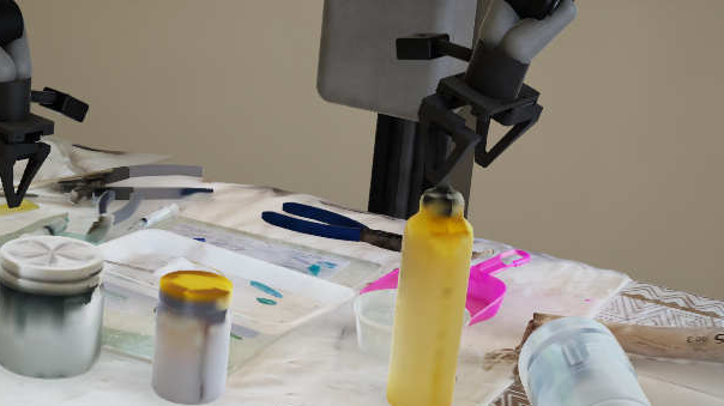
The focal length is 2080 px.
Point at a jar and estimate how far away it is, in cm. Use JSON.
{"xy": [54, 316], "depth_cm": 188.5}
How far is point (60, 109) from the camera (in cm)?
234.4
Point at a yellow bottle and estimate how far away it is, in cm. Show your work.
Pixel: (421, 279)
Edge pixels: (395, 301), (464, 310)
Apparent span = √((464 - 395)² + (310 - 301)²) = 70 px
Real span ≈ 6.3 cm
Distance from the camera = focal length · real span / apparent span = 2080 · 6.3 / 70 = 187.2 cm
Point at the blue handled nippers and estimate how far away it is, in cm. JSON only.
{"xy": [335, 225], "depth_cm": 235.5}
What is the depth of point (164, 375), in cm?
187.7
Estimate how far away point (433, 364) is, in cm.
188.1
